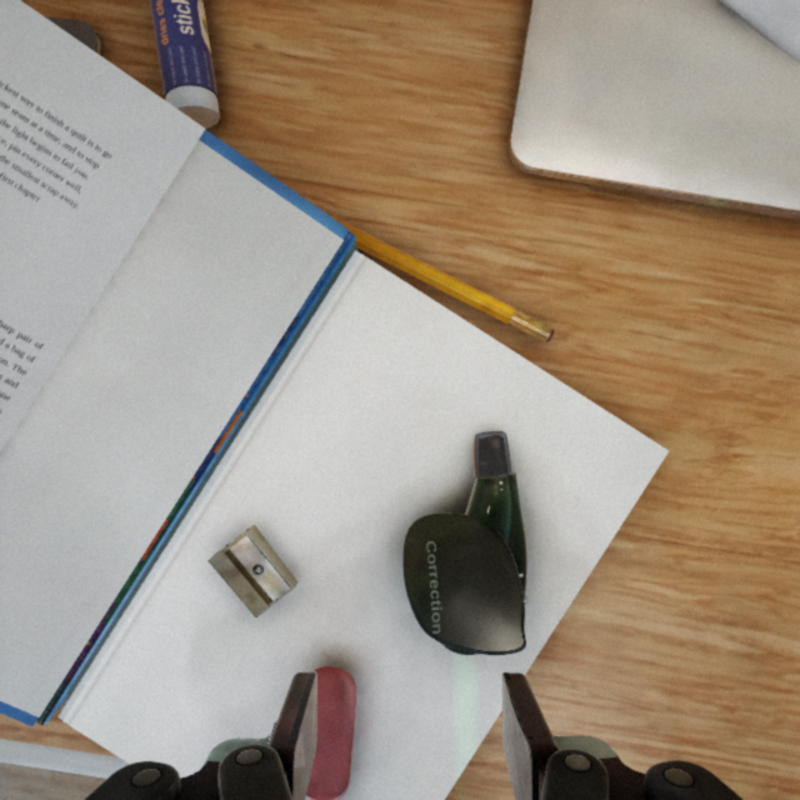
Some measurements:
Starting from the current fingertip position, how should the arm move in the gripper frame to reach the yellow pencil at 463,291, in inches?
Answer:
right by 1.0 inches; up by 5.2 inches; forward by 3.7 inches
up or down, tool frame, gripper line to the pencil sharpener, how far
In inches, please.
Answer:
up by 0.5 inches
Would a move to the left bring the gripper in line with the dark green correction tape?
Answer:
nope
Check whether the pencil sharpener lies right of the TCP.
Answer:
nope
How far up or down in the gripper frame must the TCP shift to be aligned with the dark green correction tape, in inches?
Answer:
up by 1.0 inches
Is point 136,193 sitting left or right of the fingertips?
Answer:
left
How far in front of the end effector tip, along its axis, is the pencil sharpener, in inches?
Answer:
2.5 inches
